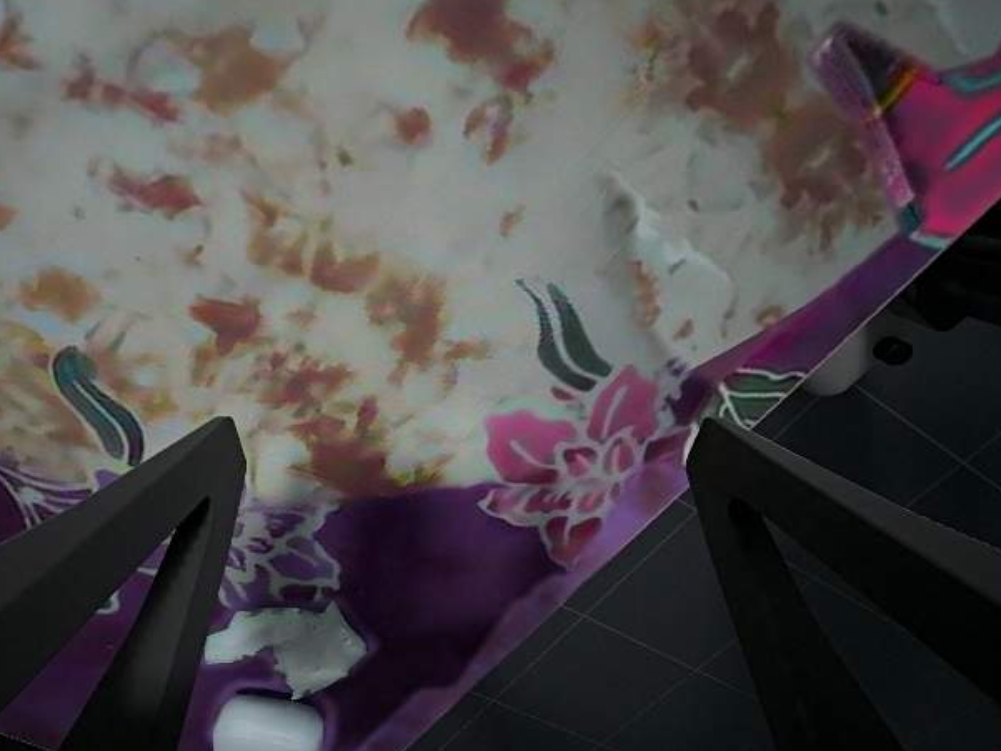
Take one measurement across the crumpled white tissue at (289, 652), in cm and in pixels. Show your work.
True size ≈ 7.9 cm
Opposite edges: (206, 660), (366, 645)
Size in pixels = √((366 − 206)² + (660 − 645)²) = 161 px
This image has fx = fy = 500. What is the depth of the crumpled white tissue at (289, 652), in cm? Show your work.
Distance from the camera = focal length × true size / size in pixels = 500 × 7.9 / 161 = 24.5 cm
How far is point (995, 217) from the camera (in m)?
0.586
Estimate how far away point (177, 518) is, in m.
0.074
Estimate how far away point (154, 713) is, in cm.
7.1
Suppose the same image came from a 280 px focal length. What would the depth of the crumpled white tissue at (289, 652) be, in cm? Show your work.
Distance from the camera = focal length × true size / size in pixels = 280 × 7.9 / 161 = 13.7 cm
